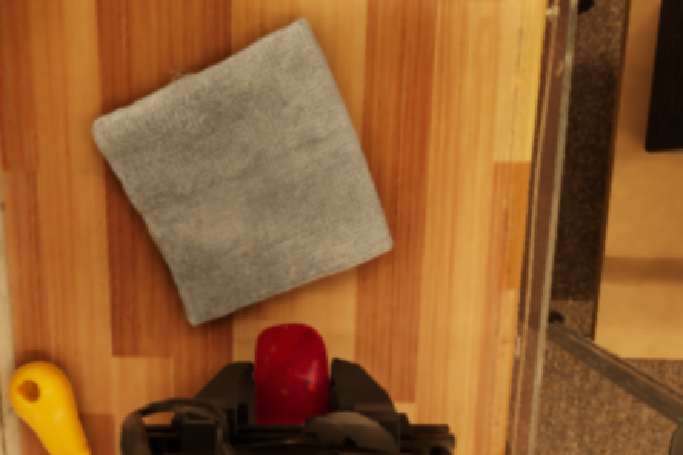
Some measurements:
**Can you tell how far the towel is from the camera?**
Roughly 23.8 cm

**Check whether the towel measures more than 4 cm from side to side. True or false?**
True

